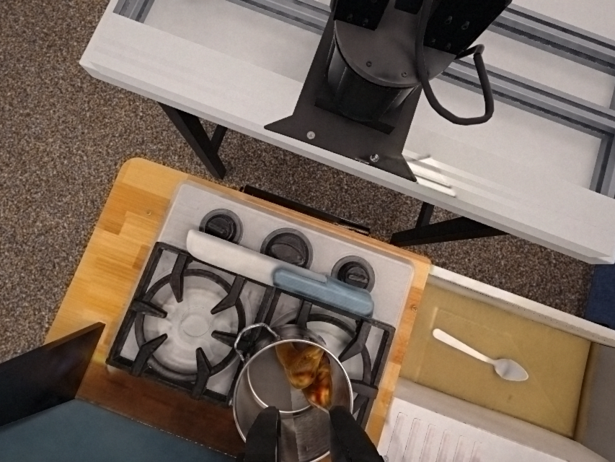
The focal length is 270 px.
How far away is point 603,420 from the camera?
16.41 inches

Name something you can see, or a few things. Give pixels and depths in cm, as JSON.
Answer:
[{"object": "toy knife", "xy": [200, 245], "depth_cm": 27.3}, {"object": "white spoon", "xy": [515, 374], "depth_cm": 41.7}, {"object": "stove knob", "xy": [282, 242], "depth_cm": 28.6}]

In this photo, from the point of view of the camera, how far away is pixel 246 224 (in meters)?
0.30

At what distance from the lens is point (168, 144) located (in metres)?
0.84

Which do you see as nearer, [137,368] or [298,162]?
[137,368]

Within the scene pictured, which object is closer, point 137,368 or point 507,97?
point 137,368

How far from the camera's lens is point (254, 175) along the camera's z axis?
861 millimetres

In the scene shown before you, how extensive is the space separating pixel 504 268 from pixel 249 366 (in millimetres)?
937

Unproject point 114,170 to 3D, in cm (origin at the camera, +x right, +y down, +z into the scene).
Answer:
(-60.9, -18.9, 81.0)

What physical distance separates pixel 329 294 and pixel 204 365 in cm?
14.4

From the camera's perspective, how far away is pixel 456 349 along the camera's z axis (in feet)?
1.42

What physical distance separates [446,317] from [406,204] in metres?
0.53

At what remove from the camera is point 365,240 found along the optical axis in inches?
13.07

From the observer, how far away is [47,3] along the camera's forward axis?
0.84 m

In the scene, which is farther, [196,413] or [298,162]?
[298,162]

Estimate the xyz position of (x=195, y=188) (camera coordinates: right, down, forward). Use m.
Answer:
(-0.129, -0.049, 0.302)

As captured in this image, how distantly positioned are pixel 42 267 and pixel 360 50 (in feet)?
3.37

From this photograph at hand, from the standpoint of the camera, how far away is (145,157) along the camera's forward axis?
0.82 m
